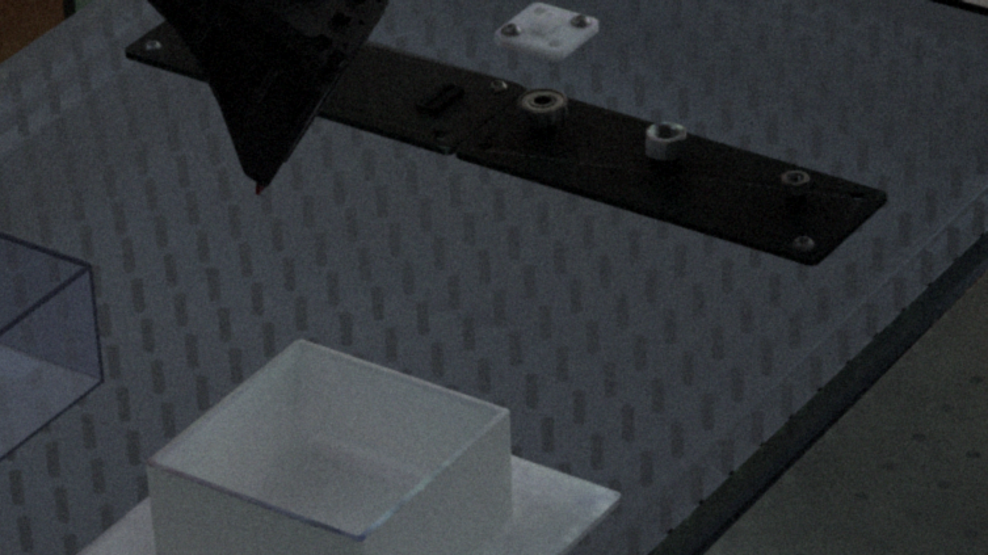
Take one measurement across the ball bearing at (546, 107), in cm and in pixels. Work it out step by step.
Real size ≈ 2.4 cm
Edge pixels: (517, 107), (567, 107)
Apparent size = 567 - 517 = 50 px
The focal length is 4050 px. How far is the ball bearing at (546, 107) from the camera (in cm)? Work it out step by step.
Distance from the camera = focal length * real size / apparent size = 4050 * 2.4 / 50 = 194.4 cm
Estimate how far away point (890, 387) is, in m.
1.725
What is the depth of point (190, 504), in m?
1.635
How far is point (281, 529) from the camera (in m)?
1.609
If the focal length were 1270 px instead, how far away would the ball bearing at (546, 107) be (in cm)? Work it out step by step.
Distance from the camera = focal length * real size / apparent size = 1270 * 2.4 / 50 = 61.0 cm
